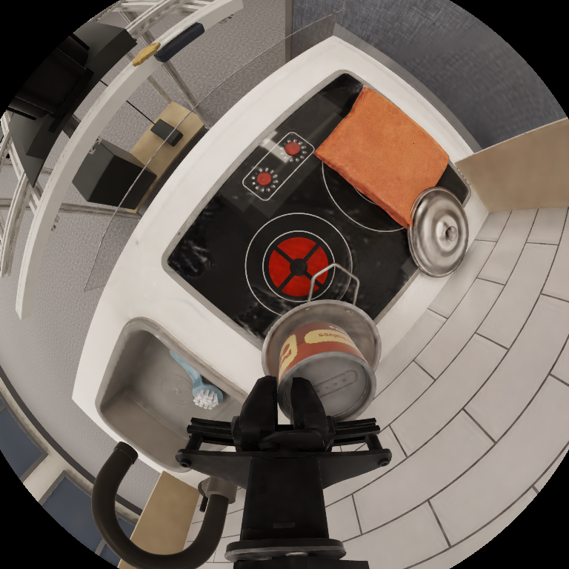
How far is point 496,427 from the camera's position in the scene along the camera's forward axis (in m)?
0.068

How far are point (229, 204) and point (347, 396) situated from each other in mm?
177

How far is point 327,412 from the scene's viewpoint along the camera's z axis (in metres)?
0.145

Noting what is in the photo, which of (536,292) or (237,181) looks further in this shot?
(237,181)

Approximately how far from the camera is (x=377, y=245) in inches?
7.33

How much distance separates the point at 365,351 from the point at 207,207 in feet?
0.611

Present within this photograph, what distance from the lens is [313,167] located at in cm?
17.5

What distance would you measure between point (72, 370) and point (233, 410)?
1.539 meters

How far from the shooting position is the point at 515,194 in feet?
0.414

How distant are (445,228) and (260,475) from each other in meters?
0.230

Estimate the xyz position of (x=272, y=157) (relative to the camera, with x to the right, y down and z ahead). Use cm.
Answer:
(-1.0, -10.9, 17.3)

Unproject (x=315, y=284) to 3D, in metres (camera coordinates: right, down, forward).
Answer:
(0.026, 0.000, 0.192)

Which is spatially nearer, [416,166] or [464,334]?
[464,334]

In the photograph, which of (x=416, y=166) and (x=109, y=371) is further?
(x=109, y=371)

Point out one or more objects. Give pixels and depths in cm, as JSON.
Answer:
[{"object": "silver pot lid", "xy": [432, 246], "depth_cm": 17.5}, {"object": "orange cloth", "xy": [390, 172], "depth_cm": 16.8}, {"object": "can", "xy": [314, 339], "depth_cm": 14.8}]

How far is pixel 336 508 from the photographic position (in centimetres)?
10.7

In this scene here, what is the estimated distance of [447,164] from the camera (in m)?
0.170

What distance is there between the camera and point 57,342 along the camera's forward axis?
918mm
